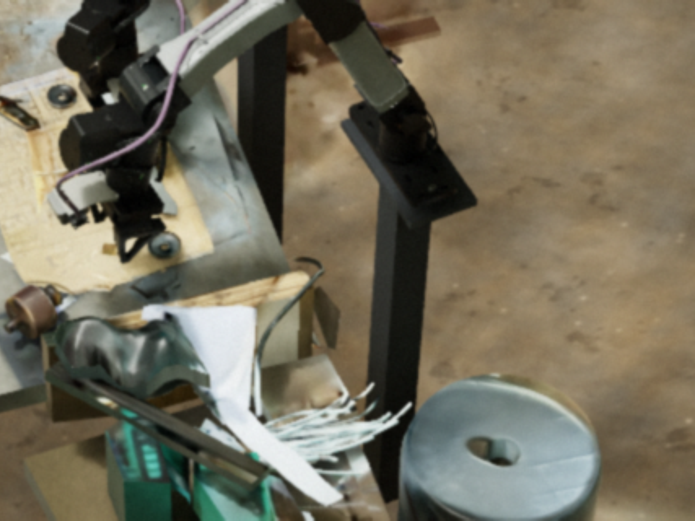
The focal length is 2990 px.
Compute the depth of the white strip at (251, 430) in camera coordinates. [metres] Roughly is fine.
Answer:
roughly 3.8 metres
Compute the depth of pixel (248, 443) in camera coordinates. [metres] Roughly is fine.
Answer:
roughly 3.8 metres
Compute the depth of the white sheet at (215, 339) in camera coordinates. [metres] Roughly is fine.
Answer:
roughly 3.8 metres
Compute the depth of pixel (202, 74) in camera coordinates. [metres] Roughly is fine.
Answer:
roughly 3.7 metres
